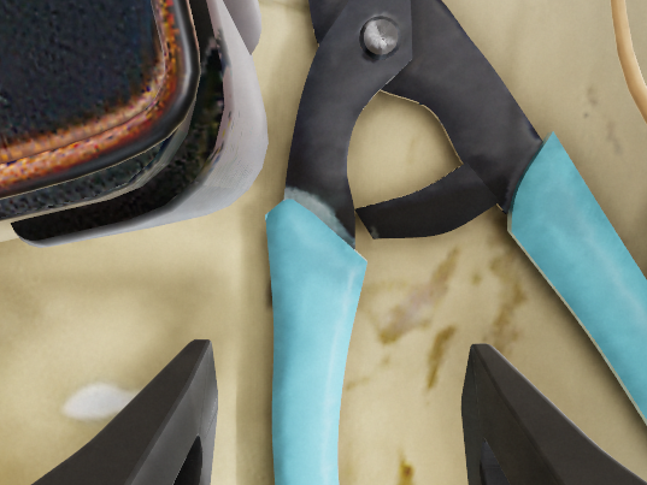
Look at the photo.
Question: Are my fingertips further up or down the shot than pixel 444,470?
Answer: Up

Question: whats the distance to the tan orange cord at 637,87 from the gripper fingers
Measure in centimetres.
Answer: 6.0 centimetres

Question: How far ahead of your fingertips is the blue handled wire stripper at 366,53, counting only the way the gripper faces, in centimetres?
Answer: 5.6 centimetres

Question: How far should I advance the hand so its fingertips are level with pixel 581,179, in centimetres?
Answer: 4.5 centimetres

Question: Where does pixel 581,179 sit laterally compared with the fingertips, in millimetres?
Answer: 49 millimetres right

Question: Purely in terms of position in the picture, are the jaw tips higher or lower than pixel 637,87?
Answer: Lower

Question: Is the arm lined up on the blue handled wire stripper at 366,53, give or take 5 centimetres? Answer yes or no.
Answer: Yes

